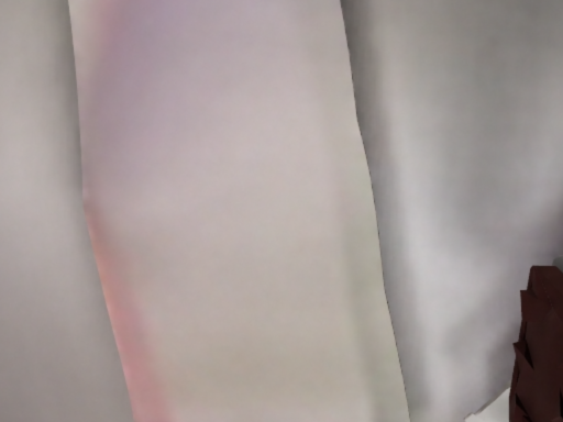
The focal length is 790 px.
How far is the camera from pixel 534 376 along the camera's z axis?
0.070 m

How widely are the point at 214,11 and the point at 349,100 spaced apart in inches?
0.63

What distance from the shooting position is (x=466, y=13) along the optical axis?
0.267ft

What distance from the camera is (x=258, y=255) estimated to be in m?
0.088

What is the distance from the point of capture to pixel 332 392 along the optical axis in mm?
95

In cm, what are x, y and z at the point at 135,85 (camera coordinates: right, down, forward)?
(-1.5, -1.3, 8.2)

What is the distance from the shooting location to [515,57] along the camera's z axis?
83mm

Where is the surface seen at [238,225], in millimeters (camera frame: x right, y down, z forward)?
(-5, 2, 87)

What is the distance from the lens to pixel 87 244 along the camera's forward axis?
0.098 meters

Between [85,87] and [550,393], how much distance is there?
0.179 feet

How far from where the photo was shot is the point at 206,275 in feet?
0.297

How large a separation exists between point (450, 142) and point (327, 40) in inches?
0.77

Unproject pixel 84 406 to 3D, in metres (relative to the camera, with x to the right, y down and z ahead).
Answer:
(-0.028, 0.027, 0.109)

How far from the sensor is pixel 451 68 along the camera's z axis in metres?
0.084

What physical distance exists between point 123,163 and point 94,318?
26mm

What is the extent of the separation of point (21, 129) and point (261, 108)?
31 mm

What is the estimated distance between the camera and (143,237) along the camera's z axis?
91mm
